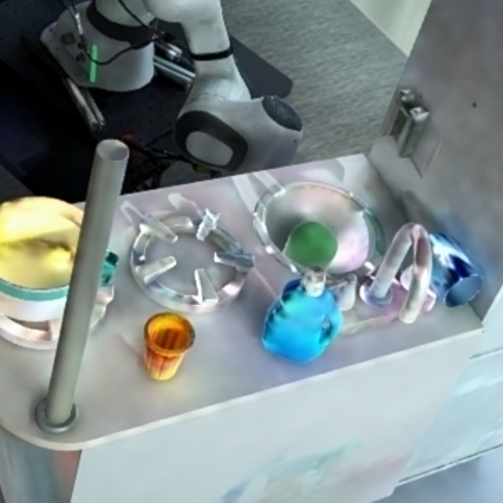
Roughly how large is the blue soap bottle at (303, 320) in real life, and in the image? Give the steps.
Real size ≈ 7.4 cm
Opposite edges: (271, 304), (335, 336)
Size in the image = √((335 − 271)² + (336 − 304)²) = 72 px
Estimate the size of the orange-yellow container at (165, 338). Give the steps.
Real size ≈ 6.7 cm
Opposite edges: (169, 311), (169, 376)
Size in the image = 376 − 311 = 65 px
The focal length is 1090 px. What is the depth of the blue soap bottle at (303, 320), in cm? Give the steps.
Depth = focal length × real size / size in the image = 1090 × 7.4 / 72 = 112.0 cm
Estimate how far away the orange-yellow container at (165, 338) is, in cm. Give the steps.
Depth = focal length × real size / size in the image = 1090 × 6.7 / 65 = 112.4 cm
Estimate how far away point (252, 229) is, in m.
1.31
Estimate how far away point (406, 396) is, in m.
1.32
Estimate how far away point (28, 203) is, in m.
1.15
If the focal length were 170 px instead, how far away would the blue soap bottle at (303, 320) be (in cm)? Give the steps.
Depth = focal length × real size / size in the image = 170 × 7.4 / 72 = 17.5 cm
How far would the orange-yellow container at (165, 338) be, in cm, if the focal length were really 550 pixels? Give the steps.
Depth = focal length × real size / size in the image = 550 × 6.7 / 65 = 56.7 cm
